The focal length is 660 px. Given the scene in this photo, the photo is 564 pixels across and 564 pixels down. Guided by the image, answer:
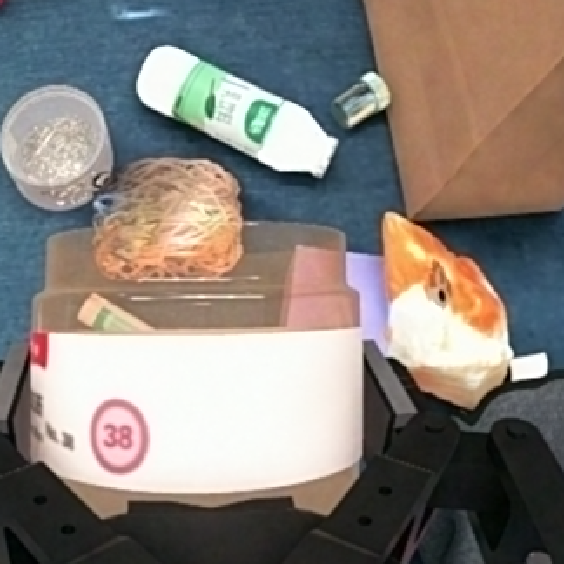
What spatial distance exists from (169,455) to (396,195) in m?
0.29

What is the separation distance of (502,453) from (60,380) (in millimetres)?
96

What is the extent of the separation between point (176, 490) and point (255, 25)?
34.7 centimetres

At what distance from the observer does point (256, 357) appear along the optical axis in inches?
5.23

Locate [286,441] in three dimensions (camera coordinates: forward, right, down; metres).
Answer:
(0.135, 0.002, 0.033)

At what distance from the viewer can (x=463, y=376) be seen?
1.027 feet

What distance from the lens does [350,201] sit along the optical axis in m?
0.39

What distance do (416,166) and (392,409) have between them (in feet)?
0.80

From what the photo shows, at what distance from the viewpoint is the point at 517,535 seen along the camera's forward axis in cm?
12.2

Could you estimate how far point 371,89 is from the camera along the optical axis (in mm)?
381

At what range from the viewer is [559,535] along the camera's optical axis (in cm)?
11.3

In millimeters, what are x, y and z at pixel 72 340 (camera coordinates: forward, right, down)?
(136, -44, 13)

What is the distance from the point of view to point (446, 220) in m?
0.40

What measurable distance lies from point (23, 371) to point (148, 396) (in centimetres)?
4.3

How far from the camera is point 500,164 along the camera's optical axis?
326mm

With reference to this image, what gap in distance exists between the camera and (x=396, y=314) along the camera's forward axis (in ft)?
1.00

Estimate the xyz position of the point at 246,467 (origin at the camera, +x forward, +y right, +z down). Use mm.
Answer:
(131, -6, 37)

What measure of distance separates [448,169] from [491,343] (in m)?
0.09
